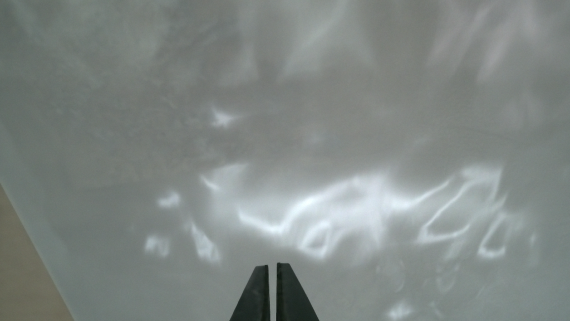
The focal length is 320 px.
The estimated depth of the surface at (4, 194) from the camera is 131 mm.
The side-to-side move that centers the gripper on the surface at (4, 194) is 110 mm left.
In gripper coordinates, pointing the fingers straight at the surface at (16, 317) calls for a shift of 125 mm left and 63 mm down.
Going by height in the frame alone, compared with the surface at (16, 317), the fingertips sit higher.
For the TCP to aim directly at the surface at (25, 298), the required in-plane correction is 117 mm left and 51 mm down.
